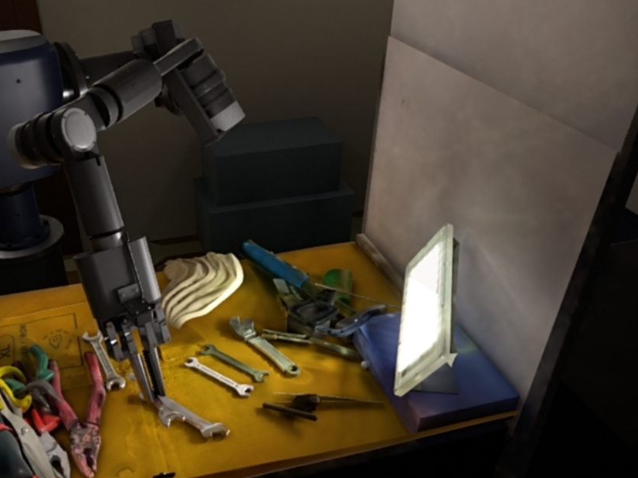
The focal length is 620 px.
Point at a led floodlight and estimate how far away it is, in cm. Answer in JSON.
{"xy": [432, 340], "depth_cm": 74.8}
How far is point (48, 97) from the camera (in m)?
1.14
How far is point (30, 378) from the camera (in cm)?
87.1
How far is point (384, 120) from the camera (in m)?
1.04
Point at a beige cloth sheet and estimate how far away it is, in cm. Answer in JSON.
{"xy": [205, 283], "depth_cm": 102.6}
